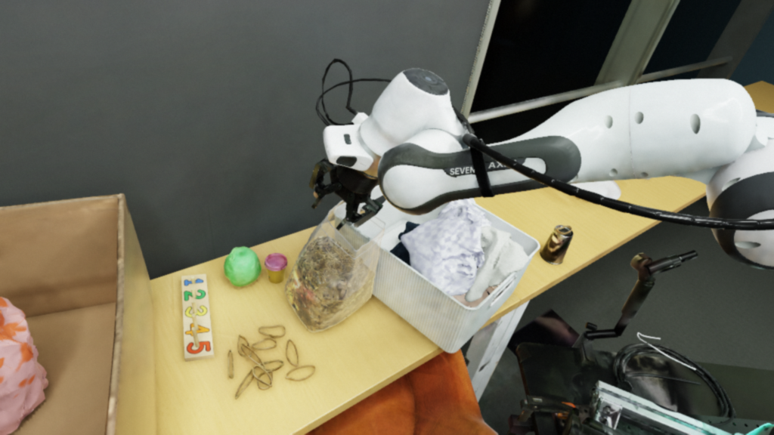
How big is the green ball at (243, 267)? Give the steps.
Real span ≈ 8.0 cm
Opposite edges: (229, 253), (255, 280)
Span in pixels = sqrt((255 - 229)^2 + (280 - 253)^2) = 37 px
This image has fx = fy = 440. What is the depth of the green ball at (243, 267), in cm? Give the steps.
Depth = focal length * real span / span in pixels = 440 * 8.0 / 37 = 95.1 cm
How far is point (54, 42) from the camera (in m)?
0.653
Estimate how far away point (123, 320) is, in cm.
57.3
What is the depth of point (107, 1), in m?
0.662
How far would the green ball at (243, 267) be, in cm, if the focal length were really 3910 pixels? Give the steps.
Depth = focal length * real span / span in pixels = 3910 * 8.0 / 37 = 845.4 cm
